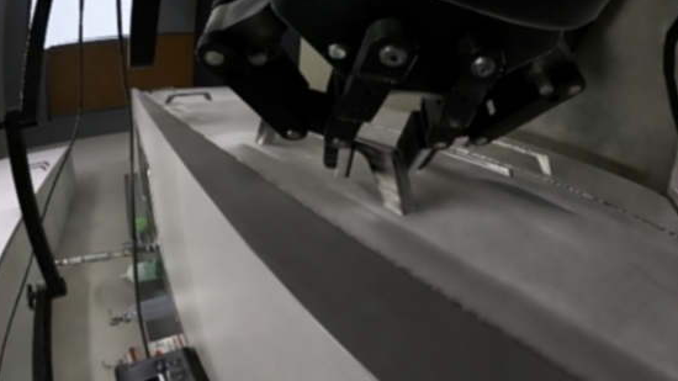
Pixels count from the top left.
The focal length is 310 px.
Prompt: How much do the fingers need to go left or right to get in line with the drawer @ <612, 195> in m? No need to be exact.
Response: 0.42m to the right

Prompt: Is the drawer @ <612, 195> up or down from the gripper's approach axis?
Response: Up

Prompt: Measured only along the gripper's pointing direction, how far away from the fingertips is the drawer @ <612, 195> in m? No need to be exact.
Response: Approx. 0.14m

